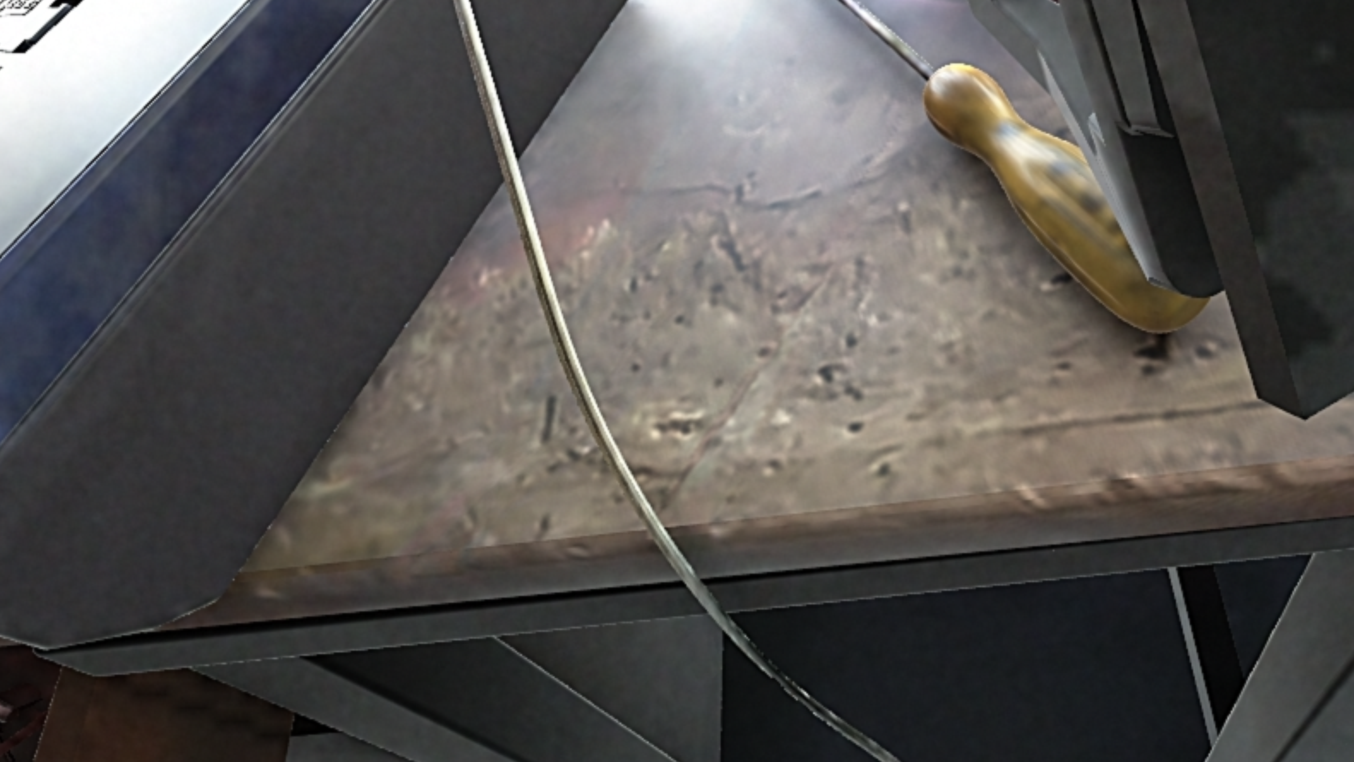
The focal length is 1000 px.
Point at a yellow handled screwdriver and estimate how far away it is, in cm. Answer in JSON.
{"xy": [1068, 225], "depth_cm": 23.1}
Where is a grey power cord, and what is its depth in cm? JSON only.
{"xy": [485, 88], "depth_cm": 21.4}
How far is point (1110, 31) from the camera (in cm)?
9.7
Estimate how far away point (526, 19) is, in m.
0.309
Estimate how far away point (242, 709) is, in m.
0.374
